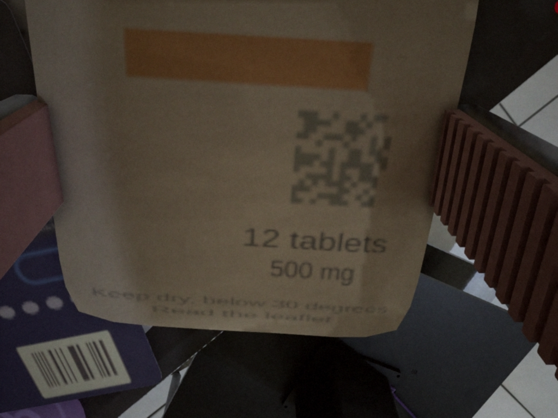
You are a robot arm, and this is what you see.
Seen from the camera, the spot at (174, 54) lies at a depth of 0.09 m.
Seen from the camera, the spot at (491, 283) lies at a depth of 0.07 m.
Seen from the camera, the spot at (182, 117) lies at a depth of 0.09 m.
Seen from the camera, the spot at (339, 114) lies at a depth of 0.09 m.
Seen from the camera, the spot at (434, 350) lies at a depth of 0.95 m.
